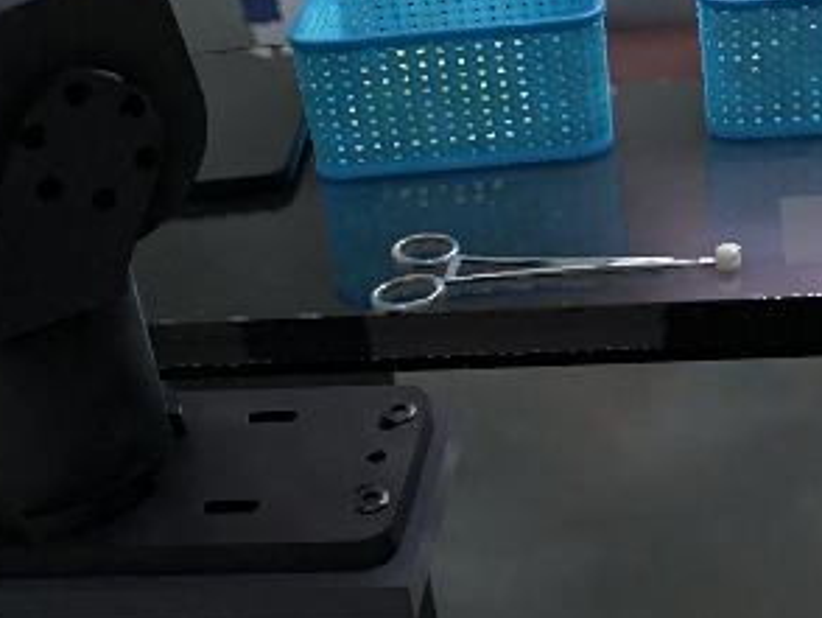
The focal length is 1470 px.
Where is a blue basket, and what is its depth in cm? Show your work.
Pixel: (566, 127)
Edge pixels: (296, 66), (606, 38)
Apparent size = √((606 − 296)² + (66 − 38)²) = 311 px
Physical size ≈ 12.5 cm
Distance = focal length × physical size ÷ apparent size = 1470 × 12.5 ÷ 311 = 59.1 cm
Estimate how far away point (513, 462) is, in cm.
131.4
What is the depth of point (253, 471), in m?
0.398
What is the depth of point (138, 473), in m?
0.387
